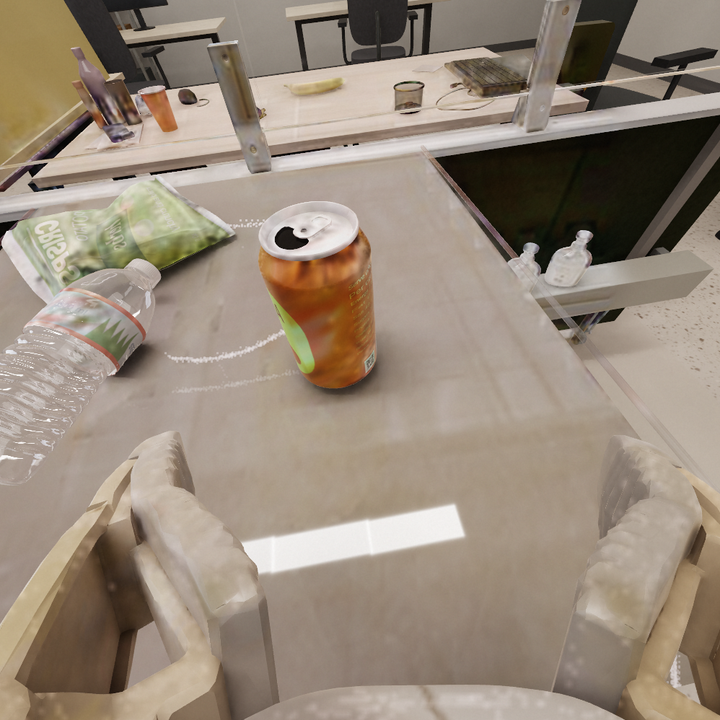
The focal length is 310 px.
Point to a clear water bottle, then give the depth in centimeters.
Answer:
(110,316), 25.1 centimeters

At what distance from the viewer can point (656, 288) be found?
3.008 ft

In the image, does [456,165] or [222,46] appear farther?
[456,165]

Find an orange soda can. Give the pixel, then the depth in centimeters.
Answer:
[304,251], 16.3 centimeters

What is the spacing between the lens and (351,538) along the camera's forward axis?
0.613ft

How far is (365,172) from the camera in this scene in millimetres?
483

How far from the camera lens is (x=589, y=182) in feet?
2.56

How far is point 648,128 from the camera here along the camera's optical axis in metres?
0.70

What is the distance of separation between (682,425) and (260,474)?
4.795ft

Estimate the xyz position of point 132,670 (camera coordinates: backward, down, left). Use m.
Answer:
(-0.160, 0.157, 0.115)

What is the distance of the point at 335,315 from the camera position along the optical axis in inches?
7.08

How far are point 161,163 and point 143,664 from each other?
44.98 inches

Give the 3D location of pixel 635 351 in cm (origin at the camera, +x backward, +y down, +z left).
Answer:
(-126.6, -3.3, -111.6)

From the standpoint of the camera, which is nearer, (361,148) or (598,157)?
(361,148)

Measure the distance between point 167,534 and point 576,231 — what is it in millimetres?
1132

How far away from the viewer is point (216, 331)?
30.0 centimetres

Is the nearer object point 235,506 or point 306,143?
point 235,506

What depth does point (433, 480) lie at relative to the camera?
0.20 metres

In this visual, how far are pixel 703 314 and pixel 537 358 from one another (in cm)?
175.1
